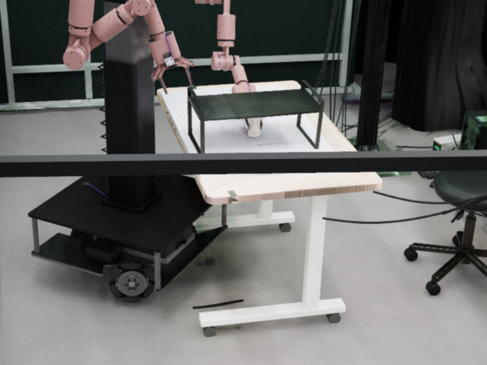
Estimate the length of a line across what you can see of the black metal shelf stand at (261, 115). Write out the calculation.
True size: about 48.9 cm
Opposite edges: (187, 119), (323, 113)
Size in the image = sqrt((323 - 187)^2 + (119 - 113)^2) = 136 px
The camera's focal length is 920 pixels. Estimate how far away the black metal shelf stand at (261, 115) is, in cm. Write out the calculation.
Distance = focal length * true size / size in the image = 920 * 48.9 / 136 = 330.8 cm
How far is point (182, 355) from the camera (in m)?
3.203
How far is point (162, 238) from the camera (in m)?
3.265
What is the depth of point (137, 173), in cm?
223.0
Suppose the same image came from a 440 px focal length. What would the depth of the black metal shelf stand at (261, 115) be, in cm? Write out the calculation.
Distance = focal length * true size / size in the image = 440 * 48.9 / 136 = 158.2 cm
